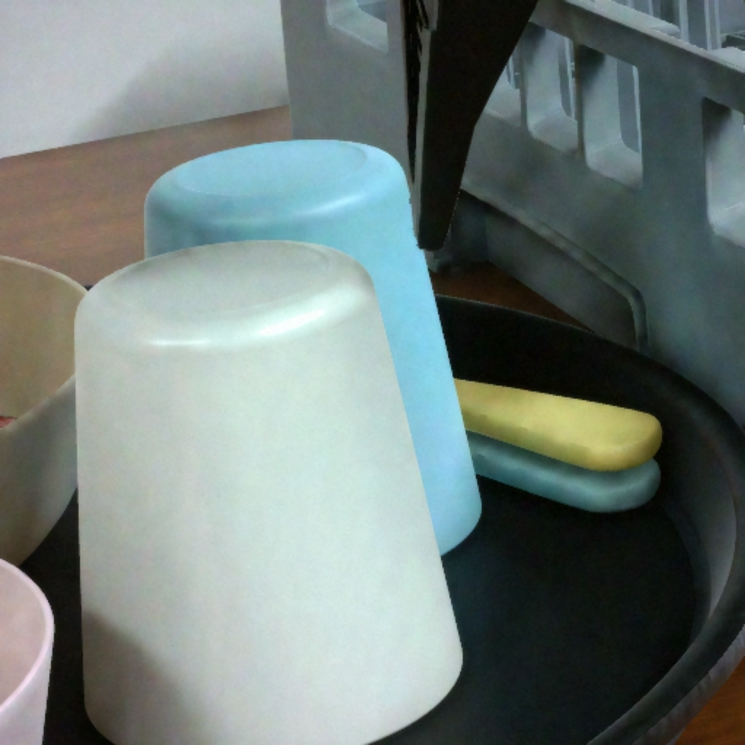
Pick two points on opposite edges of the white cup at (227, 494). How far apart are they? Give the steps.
Real size: about 6.6 cm
Opposite edges: (78, 499), (424, 489)
Apparent size = sqrt((424 - 78)^2 + (499 - 489)^2) = 346 px
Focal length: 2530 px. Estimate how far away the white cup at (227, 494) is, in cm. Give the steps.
Distance = focal length * real size / apparent size = 2530 * 6.6 / 346 = 48.3 cm
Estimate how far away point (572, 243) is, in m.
0.649
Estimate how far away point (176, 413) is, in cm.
46.0
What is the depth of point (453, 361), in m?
0.656
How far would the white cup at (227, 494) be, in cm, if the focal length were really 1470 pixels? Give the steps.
Distance = focal length * real size / apparent size = 1470 * 6.6 / 346 = 28.0 cm
